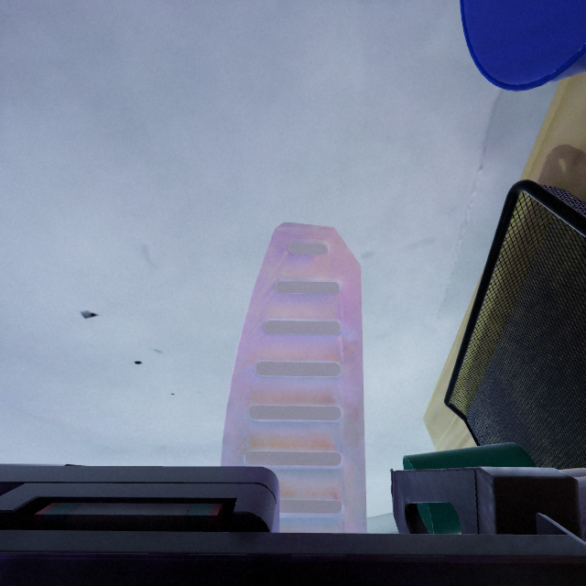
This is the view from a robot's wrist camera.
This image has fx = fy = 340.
sideways alignment to the spot at (301, 186) (centimeters; positive means left) ... -1
gripper-frame vertical shift to the spot at (301, 186) (centimeters; positive means down) ... -17
the spot at (583, 116) side relative to gripper (left/right) ... right
